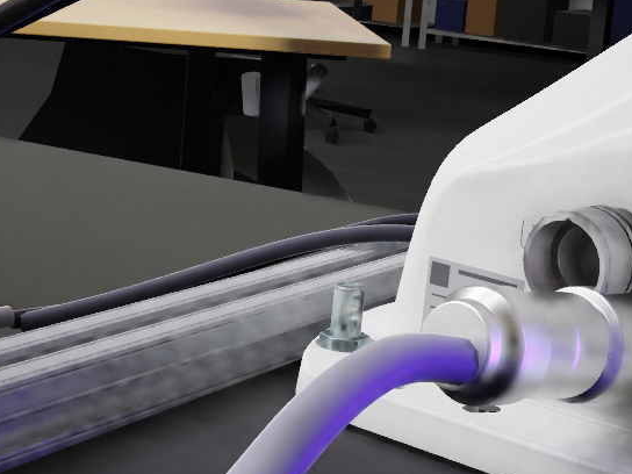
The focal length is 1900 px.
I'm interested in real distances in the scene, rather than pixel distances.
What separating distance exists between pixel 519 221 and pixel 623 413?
0.051 meters

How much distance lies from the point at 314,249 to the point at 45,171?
0.333 meters

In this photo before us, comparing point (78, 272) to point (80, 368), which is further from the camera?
point (78, 272)

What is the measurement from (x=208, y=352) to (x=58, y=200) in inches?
13.84

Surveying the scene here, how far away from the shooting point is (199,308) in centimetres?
49.9

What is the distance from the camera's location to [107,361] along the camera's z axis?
0.433 meters

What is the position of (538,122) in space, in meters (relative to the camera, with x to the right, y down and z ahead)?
(0.052, -0.027, 0.446)

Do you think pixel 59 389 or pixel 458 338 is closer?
pixel 458 338

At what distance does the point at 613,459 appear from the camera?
412 millimetres

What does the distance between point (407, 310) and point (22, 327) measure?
125 millimetres

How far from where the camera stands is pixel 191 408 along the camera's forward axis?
1.511ft

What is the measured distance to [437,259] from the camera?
1.508ft

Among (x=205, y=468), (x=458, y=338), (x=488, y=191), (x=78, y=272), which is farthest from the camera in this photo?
(x=78, y=272)

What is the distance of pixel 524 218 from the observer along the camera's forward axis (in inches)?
17.42

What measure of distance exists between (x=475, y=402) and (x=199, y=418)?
9.3 centimetres

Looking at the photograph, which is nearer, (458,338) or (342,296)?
(458,338)

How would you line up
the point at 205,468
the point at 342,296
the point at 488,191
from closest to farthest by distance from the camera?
1. the point at 205,468
2. the point at 488,191
3. the point at 342,296

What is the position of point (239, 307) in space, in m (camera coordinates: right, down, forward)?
(-0.020, 0.018, 0.487)

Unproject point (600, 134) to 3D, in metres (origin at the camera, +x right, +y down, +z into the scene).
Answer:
(0.064, -0.023, 0.430)

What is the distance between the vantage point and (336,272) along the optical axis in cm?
53.8

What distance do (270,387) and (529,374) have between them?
0.117 metres

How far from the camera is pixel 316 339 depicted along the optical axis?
490mm

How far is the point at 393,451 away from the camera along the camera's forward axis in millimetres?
441
